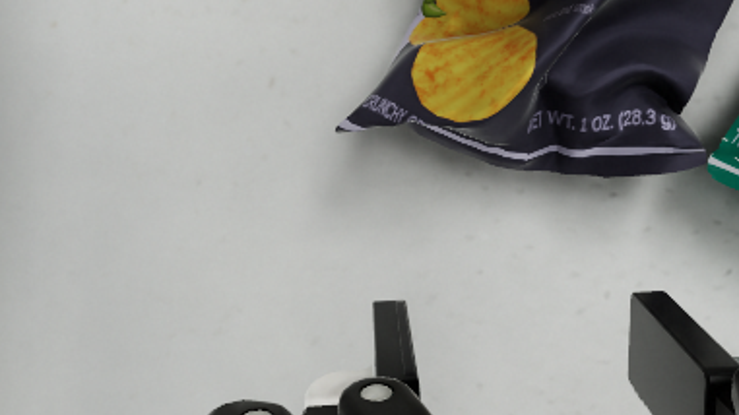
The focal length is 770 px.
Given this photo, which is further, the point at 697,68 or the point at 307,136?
the point at 307,136

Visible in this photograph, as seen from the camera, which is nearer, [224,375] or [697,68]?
[697,68]

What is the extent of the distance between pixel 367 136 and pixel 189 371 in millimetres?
120

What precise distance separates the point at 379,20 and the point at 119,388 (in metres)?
0.182

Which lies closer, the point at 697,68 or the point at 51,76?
the point at 697,68

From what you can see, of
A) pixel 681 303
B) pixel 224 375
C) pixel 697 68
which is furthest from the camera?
pixel 224 375

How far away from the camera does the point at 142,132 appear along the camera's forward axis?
29.9 cm

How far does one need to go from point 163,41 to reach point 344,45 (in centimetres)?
7.0

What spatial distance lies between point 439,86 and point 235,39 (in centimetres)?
9.2

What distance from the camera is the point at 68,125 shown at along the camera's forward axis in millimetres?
301

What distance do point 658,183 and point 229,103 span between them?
163mm

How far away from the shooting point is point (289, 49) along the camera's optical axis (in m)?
0.287

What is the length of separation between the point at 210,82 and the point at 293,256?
0.245 ft

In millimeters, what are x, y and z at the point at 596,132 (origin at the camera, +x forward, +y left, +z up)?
(250, -74, 25)

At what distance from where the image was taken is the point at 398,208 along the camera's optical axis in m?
0.293

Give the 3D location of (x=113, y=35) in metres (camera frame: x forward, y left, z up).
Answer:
(0.293, 0.099, 0.066)

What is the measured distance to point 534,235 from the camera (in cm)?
29.0

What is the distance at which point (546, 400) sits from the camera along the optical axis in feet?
0.985

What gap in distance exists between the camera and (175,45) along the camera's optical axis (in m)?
0.291

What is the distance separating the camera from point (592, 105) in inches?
9.65

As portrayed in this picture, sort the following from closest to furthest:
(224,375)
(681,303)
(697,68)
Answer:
1. (697,68)
2. (681,303)
3. (224,375)

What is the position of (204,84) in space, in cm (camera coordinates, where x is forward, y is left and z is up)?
(29.3, 6.3, 4.7)

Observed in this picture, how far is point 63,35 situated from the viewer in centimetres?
29.5
